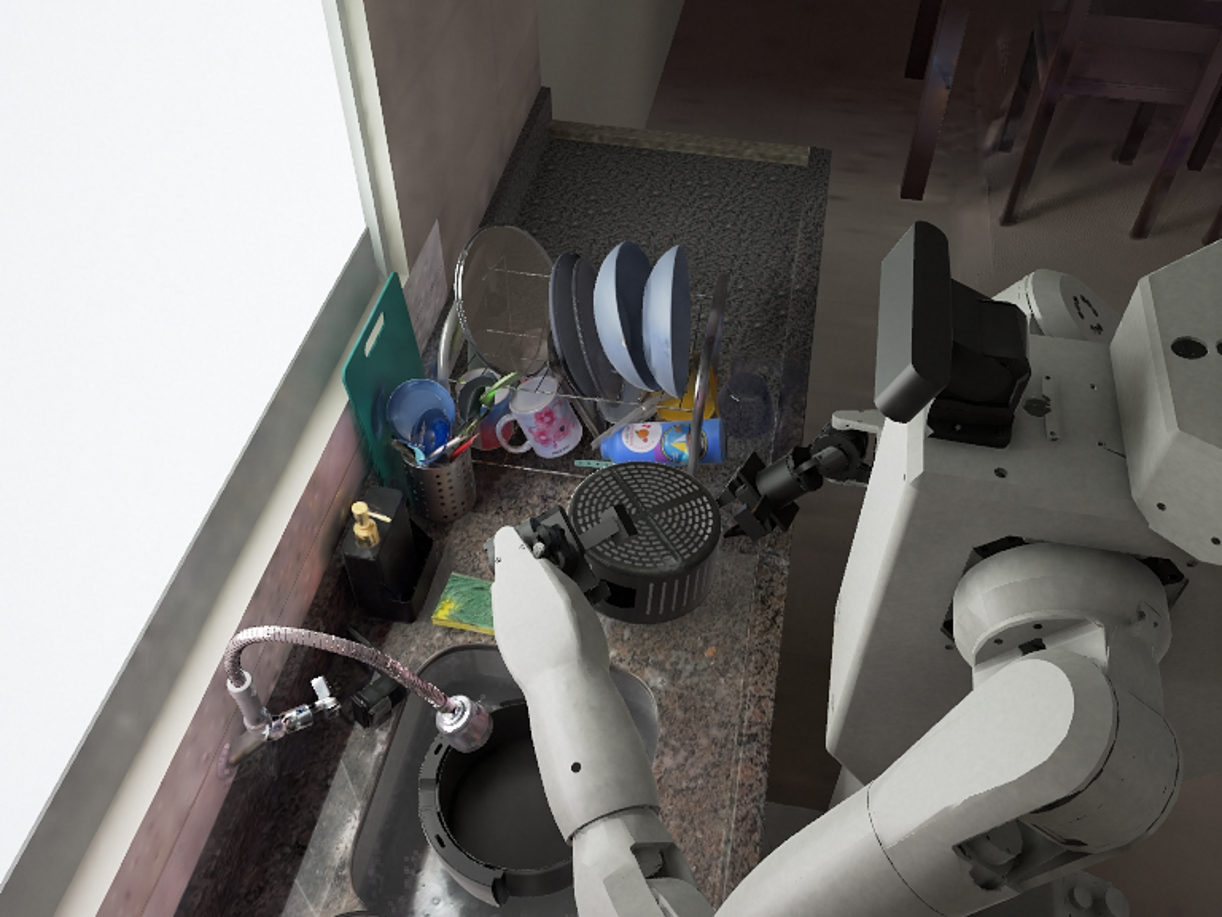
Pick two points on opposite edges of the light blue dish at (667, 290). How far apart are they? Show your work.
True span ≈ 18.3 cm
Opposite edges: (666, 253), (666, 391)
Span in the image = 391 − 253 = 138 px
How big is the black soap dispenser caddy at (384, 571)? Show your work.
True span ≈ 16.6 cm
Opposite edges: (372, 617), (404, 501)
Span in the image = √((404 − 372)² + (617 − 501)²) = 120 px
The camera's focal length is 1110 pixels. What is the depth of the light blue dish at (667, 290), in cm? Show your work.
Depth = focal length × true span ÷ span in the image = 1110 × 18.3 ÷ 138 = 147.2 cm
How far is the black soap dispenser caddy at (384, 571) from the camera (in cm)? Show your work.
Depth = focal length × true span ÷ span in the image = 1110 × 16.6 ÷ 120 = 153.6 cm
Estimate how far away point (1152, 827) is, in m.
0.75
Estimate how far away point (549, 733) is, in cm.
107.9
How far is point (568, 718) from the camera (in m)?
1.07
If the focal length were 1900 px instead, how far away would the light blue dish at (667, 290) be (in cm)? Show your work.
Depth = focal length × true span ÷ span in the image = 1900 × 18.3 ÷ 138 = 252.0 cm
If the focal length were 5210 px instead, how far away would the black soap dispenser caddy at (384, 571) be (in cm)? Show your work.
Depth = focal length × true span ÷ span in the image = 5210 × 16.6 ÷ 120 = 720.7 cm
